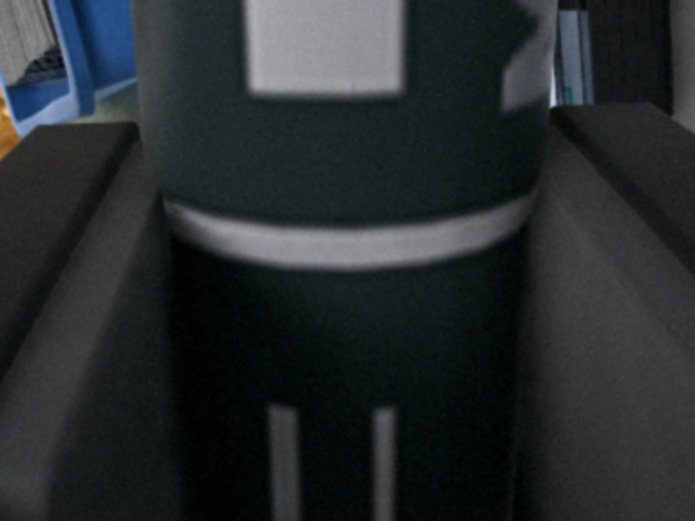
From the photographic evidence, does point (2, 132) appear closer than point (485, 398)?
No

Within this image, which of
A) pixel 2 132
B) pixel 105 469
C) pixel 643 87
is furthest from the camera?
pixel 2 132

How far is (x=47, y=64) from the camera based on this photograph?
577mm

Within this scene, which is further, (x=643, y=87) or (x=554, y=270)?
(x=643, y=87)

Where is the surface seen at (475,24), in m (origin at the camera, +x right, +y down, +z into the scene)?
(0.006, -0.011, 0.044)

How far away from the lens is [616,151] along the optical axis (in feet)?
0.172

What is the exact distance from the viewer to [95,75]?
17.69 inches

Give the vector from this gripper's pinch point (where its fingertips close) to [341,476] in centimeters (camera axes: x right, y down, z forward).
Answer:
(0.0, 0.8, -1.4)

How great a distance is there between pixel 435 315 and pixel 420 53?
1.4cm

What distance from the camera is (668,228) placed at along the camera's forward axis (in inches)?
1.67

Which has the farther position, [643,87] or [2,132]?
[2,132]

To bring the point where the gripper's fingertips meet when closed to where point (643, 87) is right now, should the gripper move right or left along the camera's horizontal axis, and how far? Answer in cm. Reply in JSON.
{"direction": "right", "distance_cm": 6.1}

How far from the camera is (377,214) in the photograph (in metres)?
0.046

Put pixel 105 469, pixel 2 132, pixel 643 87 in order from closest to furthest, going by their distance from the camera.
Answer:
pixel 105 469, pixel 643 87, pixel 2 132

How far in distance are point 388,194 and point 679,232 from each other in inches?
0.52

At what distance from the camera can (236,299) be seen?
50 mm

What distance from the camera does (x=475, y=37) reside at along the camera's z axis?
44mm

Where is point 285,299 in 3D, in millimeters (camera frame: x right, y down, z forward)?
(-3, 2, 48)

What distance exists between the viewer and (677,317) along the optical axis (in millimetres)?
36

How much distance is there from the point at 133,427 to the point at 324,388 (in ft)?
0.042

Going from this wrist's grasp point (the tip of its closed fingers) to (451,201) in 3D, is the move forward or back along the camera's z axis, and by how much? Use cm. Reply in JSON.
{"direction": "back", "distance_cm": 1.9}

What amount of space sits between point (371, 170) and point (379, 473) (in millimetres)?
17

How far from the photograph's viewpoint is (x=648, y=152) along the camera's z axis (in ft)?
0.171

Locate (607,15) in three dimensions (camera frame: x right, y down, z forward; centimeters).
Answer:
(5.1, -4.8, 18.8)

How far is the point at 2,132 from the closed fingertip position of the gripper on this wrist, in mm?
940
